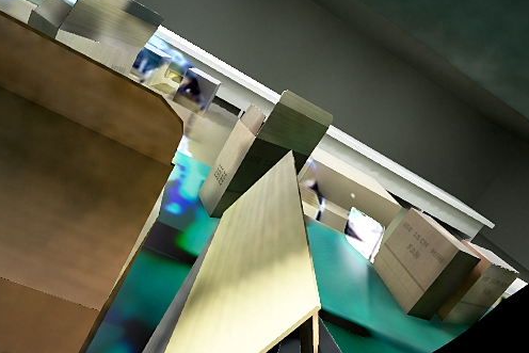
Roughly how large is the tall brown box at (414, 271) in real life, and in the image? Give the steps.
Real size ~ 24.7 cm
Edges: (393, 296), (448, 231)
Size in pixels = sqrt((448 - 393)**2 + (296 - 231)**2) = 85 px
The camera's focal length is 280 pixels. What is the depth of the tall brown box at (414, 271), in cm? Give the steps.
Depth = focal length * real size / size in pixels = 280 * 24.7 / 85 = 81.4 cm
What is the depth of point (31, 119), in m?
0.10
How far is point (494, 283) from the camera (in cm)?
84.8
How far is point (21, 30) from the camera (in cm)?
8.1
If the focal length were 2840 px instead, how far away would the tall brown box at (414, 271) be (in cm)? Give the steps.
Depth = focal length * real size / size in pixels = 2840 * 24.7 / 85 = 825.3 cm
